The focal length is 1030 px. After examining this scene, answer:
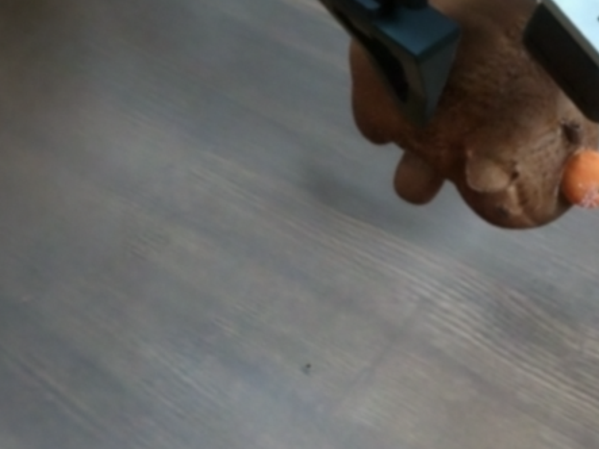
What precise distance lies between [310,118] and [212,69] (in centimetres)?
7.7

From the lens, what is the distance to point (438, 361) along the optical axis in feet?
1.599

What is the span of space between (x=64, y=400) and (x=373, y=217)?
0.185 meters

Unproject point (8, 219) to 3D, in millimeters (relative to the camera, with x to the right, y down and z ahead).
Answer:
(-166, -3, 587)

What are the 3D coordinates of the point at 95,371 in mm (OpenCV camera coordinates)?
(-103, 74, 517)

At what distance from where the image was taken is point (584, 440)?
452mm

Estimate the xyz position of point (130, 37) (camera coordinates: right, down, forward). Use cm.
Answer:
(-10.7, -11.8, 65.9)

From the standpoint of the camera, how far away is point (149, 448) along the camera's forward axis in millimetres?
487

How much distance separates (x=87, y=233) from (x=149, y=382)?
10.6 cm

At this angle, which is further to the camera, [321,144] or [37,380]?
[321,144]

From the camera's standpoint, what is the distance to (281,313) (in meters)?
0.518

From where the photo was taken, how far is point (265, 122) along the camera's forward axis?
0.596 metres

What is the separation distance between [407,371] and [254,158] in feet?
0.529

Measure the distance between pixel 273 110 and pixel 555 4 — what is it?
1.000 ft

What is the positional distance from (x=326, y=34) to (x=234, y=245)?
158mm

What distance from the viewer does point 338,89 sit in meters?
0.601

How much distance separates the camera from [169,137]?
1.977 feet

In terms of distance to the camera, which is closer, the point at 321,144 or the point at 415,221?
the point at 415,221

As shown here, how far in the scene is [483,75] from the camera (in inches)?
15.60

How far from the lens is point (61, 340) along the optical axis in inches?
20.95
